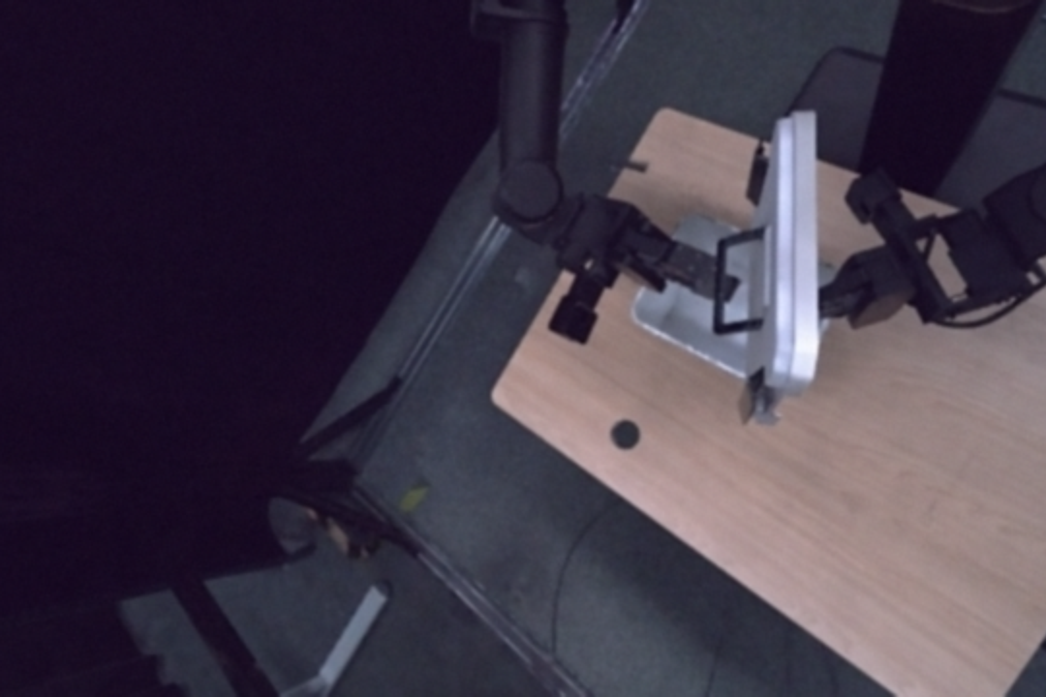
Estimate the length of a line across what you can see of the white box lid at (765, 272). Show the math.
Physical span ≈ 24.6 cm
Edges: (765, 157), (765, 424)
Apparent span = 424 - 157 = 267 px
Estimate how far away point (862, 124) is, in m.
1.19
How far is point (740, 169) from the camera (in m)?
0.89
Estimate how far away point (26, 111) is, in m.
1.07
